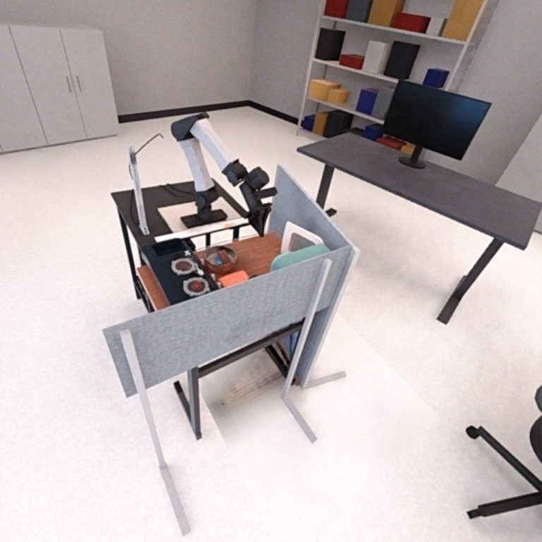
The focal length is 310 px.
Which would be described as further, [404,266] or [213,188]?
[404,266]

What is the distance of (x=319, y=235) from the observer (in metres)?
1.220

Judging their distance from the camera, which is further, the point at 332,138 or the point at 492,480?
the point at 332,138

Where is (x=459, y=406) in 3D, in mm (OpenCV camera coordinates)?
(1007, 724, 1659)

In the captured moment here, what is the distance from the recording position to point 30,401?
1.395m

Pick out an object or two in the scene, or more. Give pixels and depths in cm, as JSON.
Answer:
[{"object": "black toy stove", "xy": [180, 262], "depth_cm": 108.4}, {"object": "silver metal pot", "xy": [210, 258], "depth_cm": 118.5}]

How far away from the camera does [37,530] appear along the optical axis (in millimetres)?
1083

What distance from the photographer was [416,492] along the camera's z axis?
1326mm

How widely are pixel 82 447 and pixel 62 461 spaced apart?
0.077 m

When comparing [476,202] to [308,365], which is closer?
[308,365]

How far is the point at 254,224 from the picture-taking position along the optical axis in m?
1.197

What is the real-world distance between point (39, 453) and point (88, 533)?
0.384 m

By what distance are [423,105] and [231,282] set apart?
1.891 m

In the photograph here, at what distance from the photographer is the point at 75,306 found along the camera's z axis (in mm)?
1819

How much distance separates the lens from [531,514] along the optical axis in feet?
4.325

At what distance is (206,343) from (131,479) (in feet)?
2.569

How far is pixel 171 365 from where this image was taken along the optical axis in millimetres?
878

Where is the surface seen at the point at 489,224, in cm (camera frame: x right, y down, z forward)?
(120.3, -25.8, 170.6)
